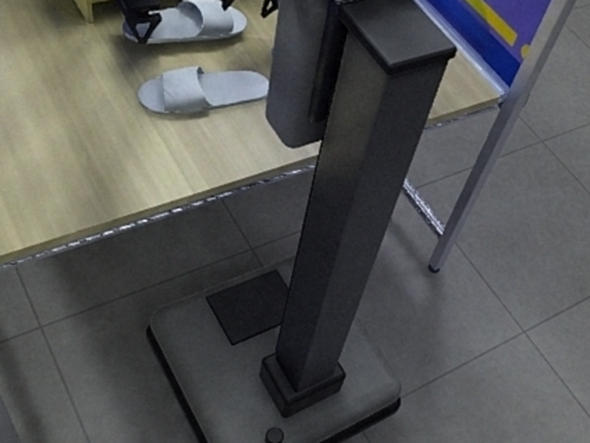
the light grey blue slipper at (182,20) → the surface at (305,152) length ... 0.41 m.
depth at the surface at (25,167) ... 1.32 m.
depth of the surface at (305,152) ... 1.43 m.
the light grey blue slipper at (182,20) distance to camera ... 1.57 m.
